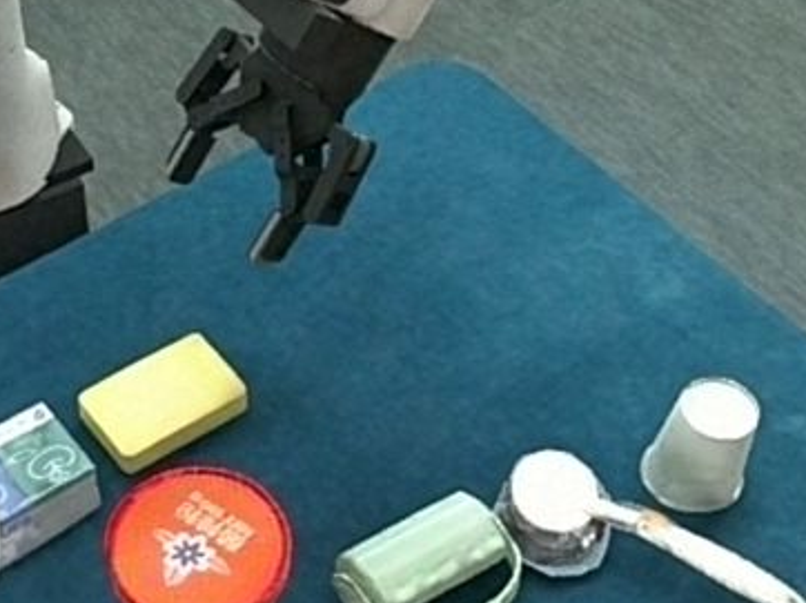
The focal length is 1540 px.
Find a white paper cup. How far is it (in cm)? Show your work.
Pixel: (704, 410)
Endpoints: (670, 507), (744, 389)
Apparent span = √((744 - 670)² + (507 - 389)²) = 139 px
Actual span ≈ 10.3 cm
Depth = focal length · actual span / apparent span = 1540 · 10.3 / 139 = 114.1 cm
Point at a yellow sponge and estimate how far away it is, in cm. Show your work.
Pixel: (136, 421)
Endpoints: (96, 440), (228, 367)
Apparent span = √((228 - 96)² + (440 - 367)²) = 151 px
Actual span ≈ 11.5 cm
Depth = focal length · actual span / apparent span = 1540 · 11.5 / 151 = 117.3 cm
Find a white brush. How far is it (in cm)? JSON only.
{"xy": [557, 488], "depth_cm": 109.7}
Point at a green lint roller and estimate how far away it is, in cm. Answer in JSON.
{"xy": [410, 557], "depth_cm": 104.6}
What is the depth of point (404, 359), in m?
1.22
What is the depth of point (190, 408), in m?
1.16
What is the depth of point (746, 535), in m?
1.11
